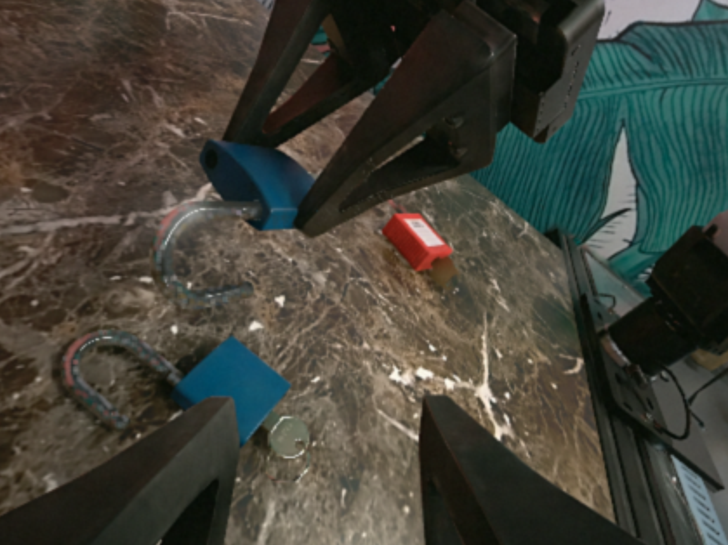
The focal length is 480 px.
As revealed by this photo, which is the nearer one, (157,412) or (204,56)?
(157,412)

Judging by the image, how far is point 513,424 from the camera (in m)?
0.31

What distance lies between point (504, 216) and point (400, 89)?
518 millimetres

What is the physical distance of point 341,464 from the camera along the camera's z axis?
0.685ft

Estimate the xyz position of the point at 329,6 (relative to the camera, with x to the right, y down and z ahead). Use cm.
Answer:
(-1.1, -8.6, 15.8)

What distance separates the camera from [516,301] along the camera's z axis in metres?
0.46

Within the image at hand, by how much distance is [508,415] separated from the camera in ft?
1.03

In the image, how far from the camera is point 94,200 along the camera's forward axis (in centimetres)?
23.3

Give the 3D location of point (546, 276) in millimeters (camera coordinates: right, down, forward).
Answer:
(212, 6, 556)

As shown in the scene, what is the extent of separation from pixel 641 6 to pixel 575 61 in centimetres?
60.9

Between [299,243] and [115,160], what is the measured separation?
113 millimetres

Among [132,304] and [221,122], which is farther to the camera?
[221,122]

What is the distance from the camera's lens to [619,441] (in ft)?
1.24

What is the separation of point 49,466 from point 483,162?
180 mm

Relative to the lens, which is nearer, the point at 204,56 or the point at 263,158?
the point at 263,158

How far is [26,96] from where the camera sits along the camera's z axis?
0.26 meters

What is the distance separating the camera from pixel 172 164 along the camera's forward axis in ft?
0.95
